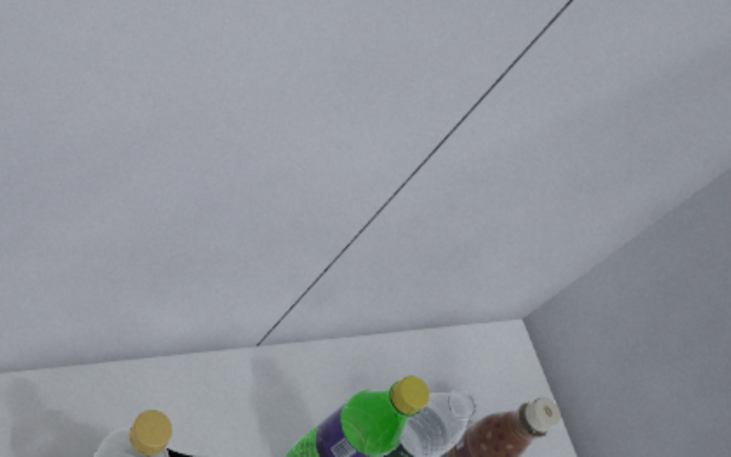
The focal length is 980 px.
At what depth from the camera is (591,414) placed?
1216 millimetres

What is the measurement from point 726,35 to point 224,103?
39.8 centimetres

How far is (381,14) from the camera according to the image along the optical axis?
0.615m

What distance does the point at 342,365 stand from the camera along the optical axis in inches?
45.19

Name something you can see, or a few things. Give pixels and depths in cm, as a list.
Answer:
- brown coffee bottle [500, 435]: 107.0 cm
- green soda bottle [353, 440]: 91.6 cm

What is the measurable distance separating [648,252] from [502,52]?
500 mm

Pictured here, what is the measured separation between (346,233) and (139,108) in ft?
1.042

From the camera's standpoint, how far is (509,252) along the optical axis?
1.075m

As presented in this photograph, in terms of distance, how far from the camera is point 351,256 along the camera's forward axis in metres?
0.955

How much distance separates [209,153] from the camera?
0.703 m

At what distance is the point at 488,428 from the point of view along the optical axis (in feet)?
3.555

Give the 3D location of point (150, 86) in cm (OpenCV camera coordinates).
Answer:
(-13.6, -9.0, 60.6)

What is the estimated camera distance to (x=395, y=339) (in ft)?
3.938

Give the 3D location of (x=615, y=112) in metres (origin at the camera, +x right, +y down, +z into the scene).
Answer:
(0.208, -0.098, 0.842)

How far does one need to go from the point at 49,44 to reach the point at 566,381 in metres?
0.875
